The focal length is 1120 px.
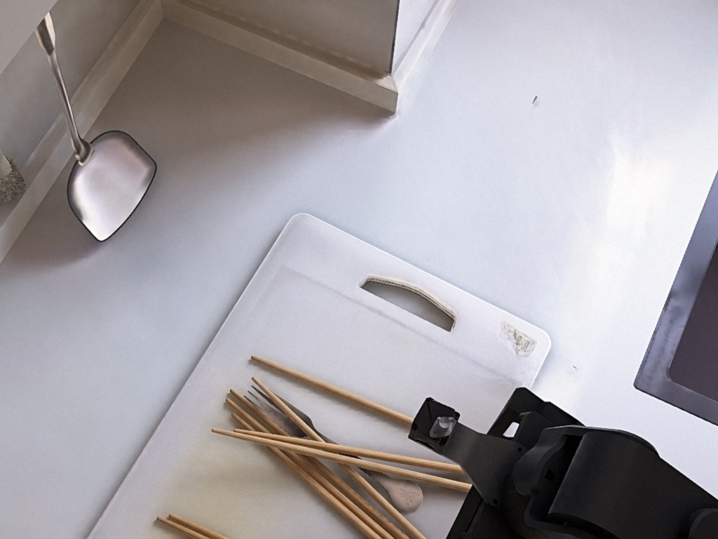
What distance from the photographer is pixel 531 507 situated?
27.53 inches

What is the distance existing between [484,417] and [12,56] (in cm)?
75.5

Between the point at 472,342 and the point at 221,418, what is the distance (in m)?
0.241

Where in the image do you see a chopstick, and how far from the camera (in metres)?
(328, 447), 0.975 metres

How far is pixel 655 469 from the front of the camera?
671mm

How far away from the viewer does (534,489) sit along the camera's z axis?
0.704 metres

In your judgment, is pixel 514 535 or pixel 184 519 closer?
pixel 514 535

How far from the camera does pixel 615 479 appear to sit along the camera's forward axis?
66.3cm

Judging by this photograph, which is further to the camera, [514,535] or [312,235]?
[312,235]

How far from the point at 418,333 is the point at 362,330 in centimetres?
5.3

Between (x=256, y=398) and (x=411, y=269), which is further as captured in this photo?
(x=411, y=269)

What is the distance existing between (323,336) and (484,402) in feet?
0.525

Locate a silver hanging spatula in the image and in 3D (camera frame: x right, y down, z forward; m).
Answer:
[116,158], at (-0.230, -0.105, 1.061)

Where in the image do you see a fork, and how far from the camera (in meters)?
(399,490), 0.980 meters

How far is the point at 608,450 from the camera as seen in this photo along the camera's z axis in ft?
2.210

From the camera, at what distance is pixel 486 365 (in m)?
1.036

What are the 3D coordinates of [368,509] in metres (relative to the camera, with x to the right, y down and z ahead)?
(0.008, 0.208, 0.969)

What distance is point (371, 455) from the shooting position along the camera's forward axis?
3.209 ft

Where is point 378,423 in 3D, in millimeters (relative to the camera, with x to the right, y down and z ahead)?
(18, 138, 1008)

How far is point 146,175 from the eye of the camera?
109.4 centimetres
